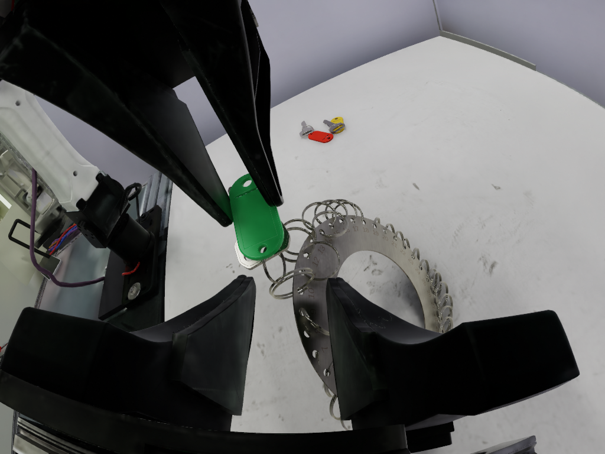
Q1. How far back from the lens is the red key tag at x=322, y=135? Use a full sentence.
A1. The distance between the lens and the red key tag at x=322, y=135 is 451 mm.

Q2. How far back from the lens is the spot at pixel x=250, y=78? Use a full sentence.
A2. The distance between the lens and the spot at pixel x=250, y=78 is 87 mm.

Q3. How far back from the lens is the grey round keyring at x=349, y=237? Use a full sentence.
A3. The distance between the lens and the grey round keyring at x=349, y=237 is 194 mm.

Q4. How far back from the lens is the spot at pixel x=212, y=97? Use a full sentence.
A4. The distance between the lens and the spot at pixel x=212, y=97 is 88 mm.

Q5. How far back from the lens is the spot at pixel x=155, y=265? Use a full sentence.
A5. The distance between the lens and the spot at pixel x=155, y=265 is 402 mm.

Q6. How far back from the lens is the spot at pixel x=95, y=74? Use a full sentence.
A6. The distance between the lens and the spot at pixel x=95, y=74 is 66 mm.

